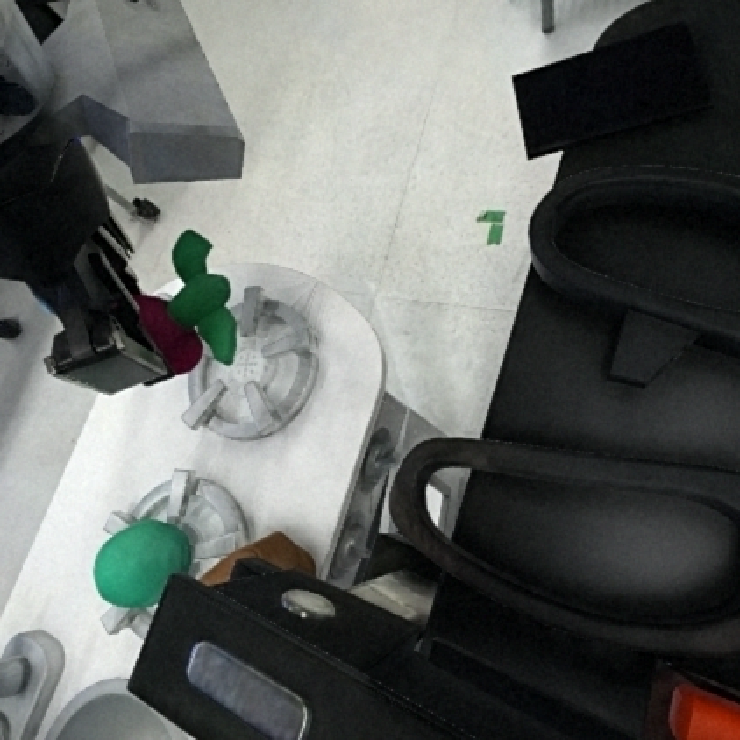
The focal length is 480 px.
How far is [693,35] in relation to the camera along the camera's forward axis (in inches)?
4.34

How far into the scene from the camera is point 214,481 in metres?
0.424

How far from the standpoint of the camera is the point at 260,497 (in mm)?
404

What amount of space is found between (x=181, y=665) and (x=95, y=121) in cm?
18.6

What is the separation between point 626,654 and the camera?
0.270 feet

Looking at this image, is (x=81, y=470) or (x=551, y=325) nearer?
(x=551, y=325)

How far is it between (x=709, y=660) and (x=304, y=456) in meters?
0.340

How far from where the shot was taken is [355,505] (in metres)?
0.411

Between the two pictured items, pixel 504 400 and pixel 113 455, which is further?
pixel 113 455

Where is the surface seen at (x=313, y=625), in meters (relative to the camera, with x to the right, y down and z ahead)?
(-0.008, 0.035, 0.067)

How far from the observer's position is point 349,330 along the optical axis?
0.418 metres

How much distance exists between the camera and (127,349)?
0.227m

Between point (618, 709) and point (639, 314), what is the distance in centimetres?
6.8

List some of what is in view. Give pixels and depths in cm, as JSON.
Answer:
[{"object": "green ball", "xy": [151, 547], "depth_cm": 35.5}]

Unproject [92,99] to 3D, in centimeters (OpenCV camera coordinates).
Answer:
(-9.6, -9.4, 16.9)

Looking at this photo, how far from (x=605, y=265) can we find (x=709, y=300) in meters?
0.020

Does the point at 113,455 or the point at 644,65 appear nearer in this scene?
the point at 644,65

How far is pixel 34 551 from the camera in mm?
477
